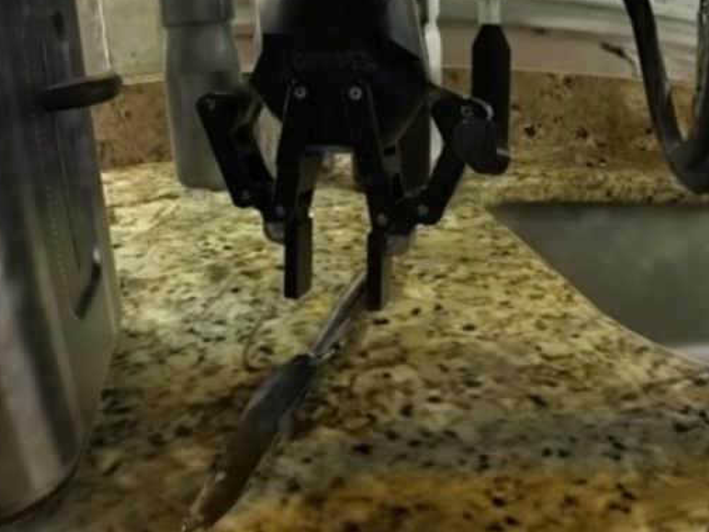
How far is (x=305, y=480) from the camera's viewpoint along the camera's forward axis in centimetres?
22.3

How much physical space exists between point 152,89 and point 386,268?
498 millimetres

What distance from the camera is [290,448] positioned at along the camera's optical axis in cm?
24.1

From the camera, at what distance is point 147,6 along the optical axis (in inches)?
26.22

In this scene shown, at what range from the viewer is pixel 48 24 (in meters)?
0.215

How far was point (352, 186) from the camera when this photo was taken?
1.950ft

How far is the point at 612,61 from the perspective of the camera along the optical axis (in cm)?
79.7

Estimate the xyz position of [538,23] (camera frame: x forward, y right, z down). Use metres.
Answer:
(0.743, 0.233, -0.302)

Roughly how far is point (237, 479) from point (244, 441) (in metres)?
0.022

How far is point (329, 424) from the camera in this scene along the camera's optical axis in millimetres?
256

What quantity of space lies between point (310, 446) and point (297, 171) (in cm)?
12.3

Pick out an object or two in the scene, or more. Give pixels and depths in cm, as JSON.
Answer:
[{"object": "dinner knife", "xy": [291, 390], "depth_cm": 27.2}]

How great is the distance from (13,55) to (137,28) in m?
0.568

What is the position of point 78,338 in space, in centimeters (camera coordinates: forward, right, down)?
(21.6, -10.0, 2.5)

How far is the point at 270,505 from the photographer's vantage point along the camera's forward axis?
0.689ft
